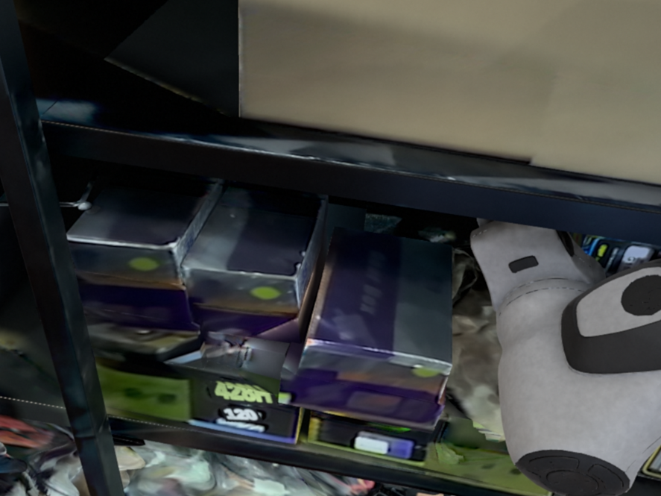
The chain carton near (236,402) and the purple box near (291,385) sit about 69 millimeters from each other.
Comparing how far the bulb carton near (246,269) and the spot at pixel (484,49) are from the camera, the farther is the bulb carton near (246,269).
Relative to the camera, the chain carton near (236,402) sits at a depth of 597 millimeters.
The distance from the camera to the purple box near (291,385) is 556 millimeters.
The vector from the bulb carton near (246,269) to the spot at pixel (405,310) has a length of 134 millimeters.
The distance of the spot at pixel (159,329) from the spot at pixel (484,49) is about 348 millimeters.
